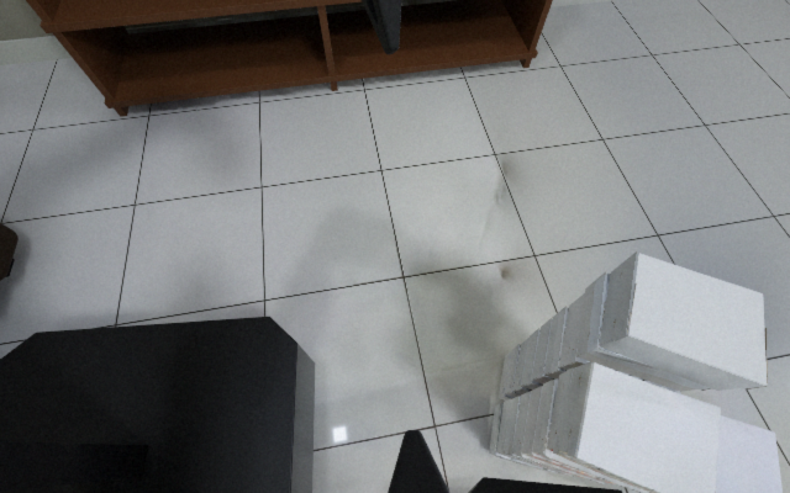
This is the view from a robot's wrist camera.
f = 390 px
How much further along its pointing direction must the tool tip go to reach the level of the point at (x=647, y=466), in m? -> 0.211 metres.
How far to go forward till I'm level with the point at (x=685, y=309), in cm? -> 28.5 centimetres.
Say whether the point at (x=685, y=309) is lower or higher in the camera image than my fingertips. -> Higher.
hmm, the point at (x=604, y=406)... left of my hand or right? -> Right.
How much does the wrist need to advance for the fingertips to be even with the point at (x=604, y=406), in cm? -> 25.7 centimetres.
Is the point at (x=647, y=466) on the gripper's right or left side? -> Right.
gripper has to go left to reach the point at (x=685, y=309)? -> No.
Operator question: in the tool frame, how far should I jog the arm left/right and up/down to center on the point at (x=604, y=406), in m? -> Right: 0.237 metres and down: 0.235 metres.
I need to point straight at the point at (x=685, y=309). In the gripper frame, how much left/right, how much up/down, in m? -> Right: 0.320 metres and down: 0.124 metres.
